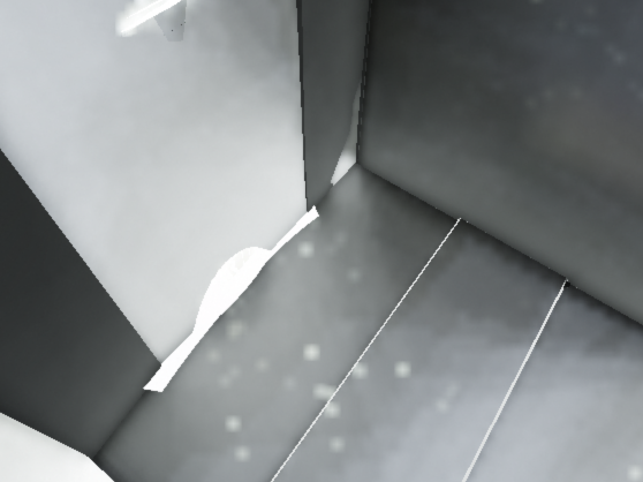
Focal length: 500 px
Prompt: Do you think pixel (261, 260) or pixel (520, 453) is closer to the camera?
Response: Pixel (520, 453), I think.

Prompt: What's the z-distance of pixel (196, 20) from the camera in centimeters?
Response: Close to 18.9 cm.

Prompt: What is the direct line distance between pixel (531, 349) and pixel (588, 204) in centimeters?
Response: Roughly 10.1 cm.

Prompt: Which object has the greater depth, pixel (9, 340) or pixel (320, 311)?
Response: It's pixel (320, 311).

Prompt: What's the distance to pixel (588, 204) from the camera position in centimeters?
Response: 29.1 cm or so.

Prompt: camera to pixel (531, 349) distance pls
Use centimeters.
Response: Approximately 32.4 cm.

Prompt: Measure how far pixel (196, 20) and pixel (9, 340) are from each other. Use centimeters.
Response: My estimate is 13.8 cm.

